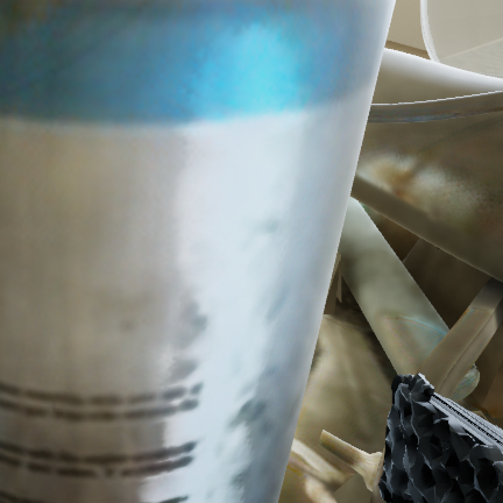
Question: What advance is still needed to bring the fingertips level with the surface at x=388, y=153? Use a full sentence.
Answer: Depth-wise, along the approach, the surface at x=388, y=153 lies in front of the fingers by 117 mm.

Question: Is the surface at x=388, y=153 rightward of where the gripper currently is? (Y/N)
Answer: Y

